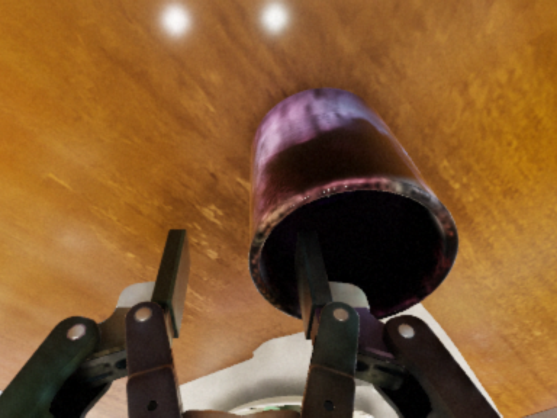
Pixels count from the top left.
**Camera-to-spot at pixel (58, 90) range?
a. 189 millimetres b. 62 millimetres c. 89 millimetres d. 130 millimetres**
a.

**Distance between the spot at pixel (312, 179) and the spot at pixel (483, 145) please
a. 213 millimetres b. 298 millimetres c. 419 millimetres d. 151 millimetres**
d.

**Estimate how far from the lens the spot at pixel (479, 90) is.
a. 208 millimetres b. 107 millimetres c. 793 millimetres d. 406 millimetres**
a.

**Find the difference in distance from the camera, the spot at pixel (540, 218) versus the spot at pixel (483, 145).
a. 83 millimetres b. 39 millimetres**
b.

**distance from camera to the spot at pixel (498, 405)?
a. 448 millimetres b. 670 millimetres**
a.

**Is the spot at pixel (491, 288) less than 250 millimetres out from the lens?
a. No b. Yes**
a.

